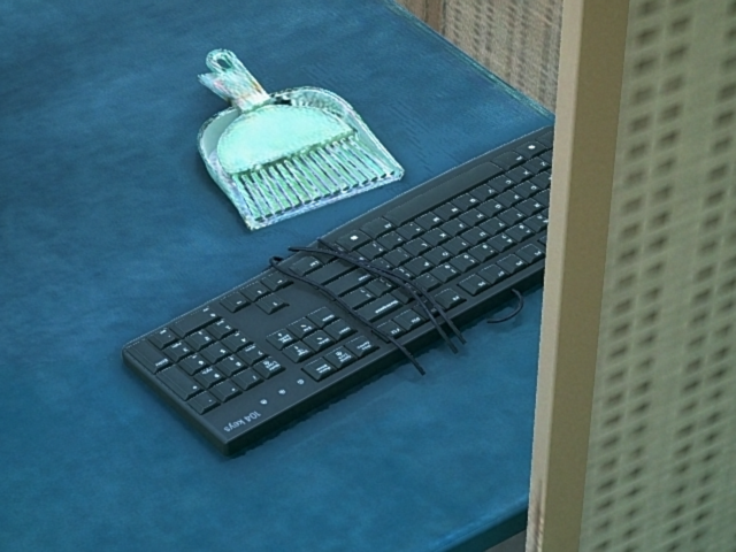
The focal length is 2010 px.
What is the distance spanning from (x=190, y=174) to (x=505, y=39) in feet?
2.34

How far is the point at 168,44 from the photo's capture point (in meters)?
1.80

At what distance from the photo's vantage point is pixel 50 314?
151.5 centimetres

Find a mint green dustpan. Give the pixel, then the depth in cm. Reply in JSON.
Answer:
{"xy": [296, 159], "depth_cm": 165.0}

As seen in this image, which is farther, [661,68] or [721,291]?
[721,291]

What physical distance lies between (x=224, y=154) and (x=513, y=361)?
12.82 inches

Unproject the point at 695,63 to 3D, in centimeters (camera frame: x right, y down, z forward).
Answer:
(18.1, -11.8, 111.2)

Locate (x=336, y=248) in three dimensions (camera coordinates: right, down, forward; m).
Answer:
(-0.024, -0.021, 1.536)

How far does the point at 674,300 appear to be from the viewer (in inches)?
48.19

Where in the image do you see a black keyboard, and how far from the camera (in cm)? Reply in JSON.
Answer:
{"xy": [260, 376], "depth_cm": 143.3}

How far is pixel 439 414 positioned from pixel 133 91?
483mm

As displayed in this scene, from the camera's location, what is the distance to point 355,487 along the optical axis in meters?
1.37

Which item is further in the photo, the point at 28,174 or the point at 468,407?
the point at 28,174

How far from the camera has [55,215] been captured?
161.0 cm

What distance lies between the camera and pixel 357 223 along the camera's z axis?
157.9cm

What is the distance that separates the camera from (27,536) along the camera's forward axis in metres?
1.34

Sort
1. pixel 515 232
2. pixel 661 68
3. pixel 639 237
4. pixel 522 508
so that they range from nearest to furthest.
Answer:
pixel 661 68
pixel 639 237
pixel 522 508
pixel 515 232

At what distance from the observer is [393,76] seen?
1761 mm

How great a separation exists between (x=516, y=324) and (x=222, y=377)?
0.753ft
